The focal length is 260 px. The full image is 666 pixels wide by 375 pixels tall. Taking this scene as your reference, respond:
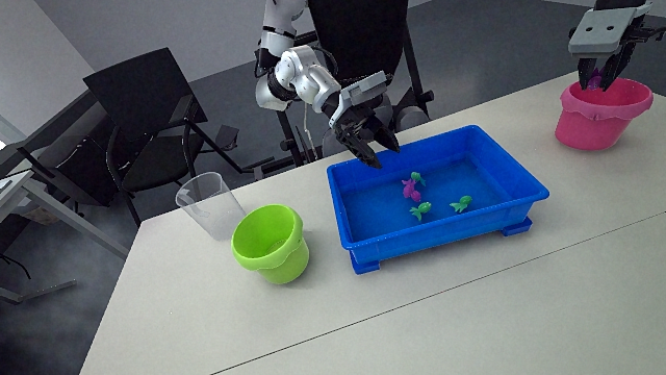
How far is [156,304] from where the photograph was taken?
1.563ft

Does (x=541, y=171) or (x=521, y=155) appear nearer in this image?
(x=541, y=171)

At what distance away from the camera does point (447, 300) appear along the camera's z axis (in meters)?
0.368

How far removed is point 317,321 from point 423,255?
0.637 ft

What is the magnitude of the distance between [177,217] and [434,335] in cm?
60.9

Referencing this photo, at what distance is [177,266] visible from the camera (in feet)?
1.738

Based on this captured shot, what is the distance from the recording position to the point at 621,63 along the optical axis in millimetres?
373

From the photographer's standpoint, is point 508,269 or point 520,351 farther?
point 508,269

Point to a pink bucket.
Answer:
(594, 129)

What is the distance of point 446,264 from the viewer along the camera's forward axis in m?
0.405

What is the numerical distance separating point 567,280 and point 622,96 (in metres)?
0.382

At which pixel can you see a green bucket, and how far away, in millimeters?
(271, 226), 481 millimeters

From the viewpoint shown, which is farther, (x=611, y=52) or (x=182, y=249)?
(x=182, y=249)

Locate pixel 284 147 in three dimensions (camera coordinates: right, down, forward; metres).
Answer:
(-0.174, -0.144, 0.935)

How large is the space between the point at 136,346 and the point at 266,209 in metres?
0.305

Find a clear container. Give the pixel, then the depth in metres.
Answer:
(224,206), 0.506 metres

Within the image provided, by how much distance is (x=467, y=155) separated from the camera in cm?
52.6

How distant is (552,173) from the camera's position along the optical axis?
477 millimetres

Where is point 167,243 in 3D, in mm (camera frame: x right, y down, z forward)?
(-373, 125, 584)

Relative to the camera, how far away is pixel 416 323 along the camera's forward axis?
35.7 centimetres
